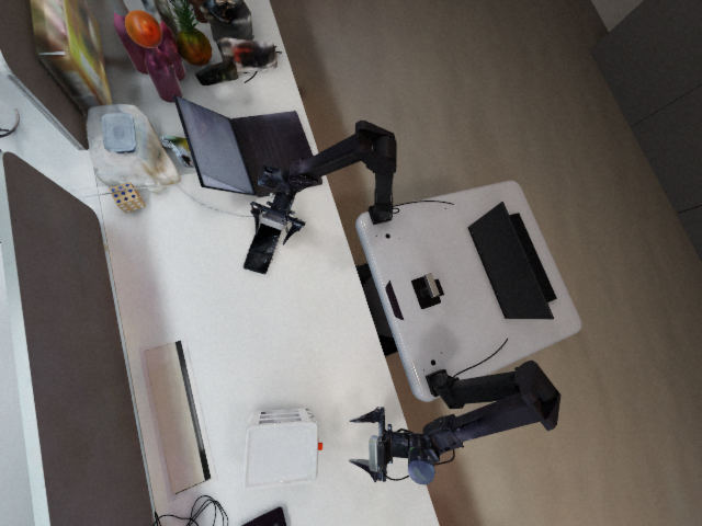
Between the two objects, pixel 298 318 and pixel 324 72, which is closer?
pixel 298 318

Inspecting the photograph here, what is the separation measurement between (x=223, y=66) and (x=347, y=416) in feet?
4.080

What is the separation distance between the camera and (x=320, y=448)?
0.760 m

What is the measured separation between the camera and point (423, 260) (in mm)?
1115

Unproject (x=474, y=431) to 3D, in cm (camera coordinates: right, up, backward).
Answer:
(28.2, -38.4, -68.7)

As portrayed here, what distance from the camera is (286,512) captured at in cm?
82.0

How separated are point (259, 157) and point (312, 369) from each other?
0.730m

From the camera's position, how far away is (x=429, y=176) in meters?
2.144

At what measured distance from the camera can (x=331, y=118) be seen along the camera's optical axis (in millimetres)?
2063

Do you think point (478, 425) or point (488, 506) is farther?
point (488, 506)

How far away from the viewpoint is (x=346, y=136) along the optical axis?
2056 mm

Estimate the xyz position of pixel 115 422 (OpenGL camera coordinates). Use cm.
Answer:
(-53.5, -36.3, -68.5)

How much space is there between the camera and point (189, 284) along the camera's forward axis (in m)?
0.901

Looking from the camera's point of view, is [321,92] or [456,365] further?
[321,92]

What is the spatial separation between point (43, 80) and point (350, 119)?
1646mm

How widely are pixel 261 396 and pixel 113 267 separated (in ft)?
1.847

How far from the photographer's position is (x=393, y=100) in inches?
88.07
